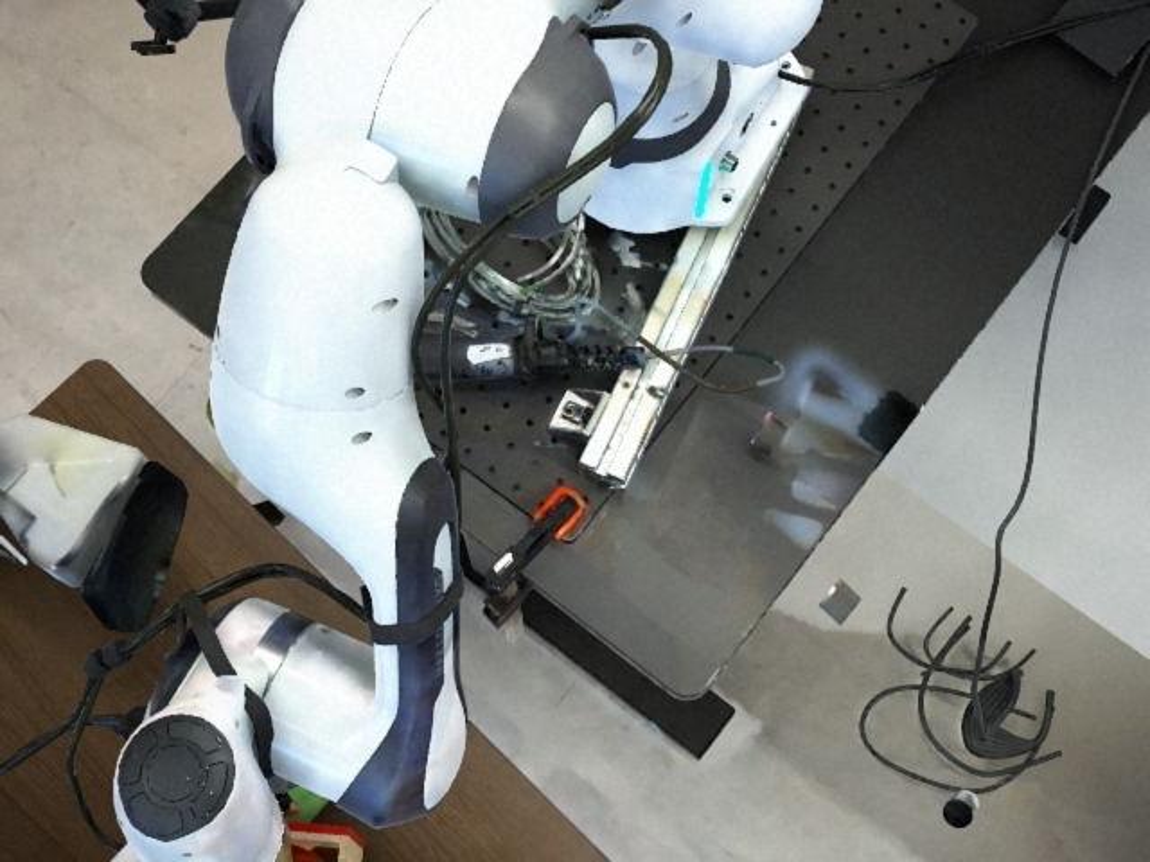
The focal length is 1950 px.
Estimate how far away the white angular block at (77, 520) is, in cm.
148.9
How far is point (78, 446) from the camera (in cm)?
148.8
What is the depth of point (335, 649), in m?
1.19
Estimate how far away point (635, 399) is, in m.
1.58
